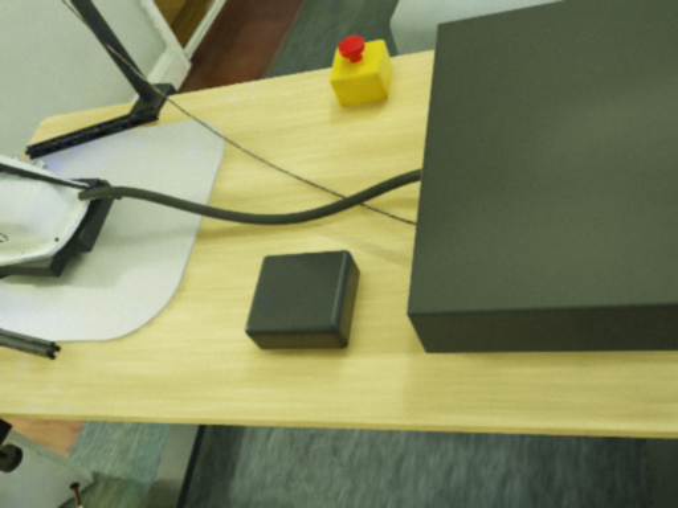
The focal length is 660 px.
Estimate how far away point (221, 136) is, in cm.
106.3
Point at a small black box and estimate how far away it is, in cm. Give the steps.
Location: (282, 306)
Opposite edges: (253, 300), (356, 300)
Size in pixels = 356 − 253 = 103 px
Real size ≈ 12.5 cm
Depth = focal length × real size / size in pixels = 660 × 12.5 / 103 = 80.1 cm
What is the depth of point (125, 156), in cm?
114.7
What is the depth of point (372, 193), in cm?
88.4
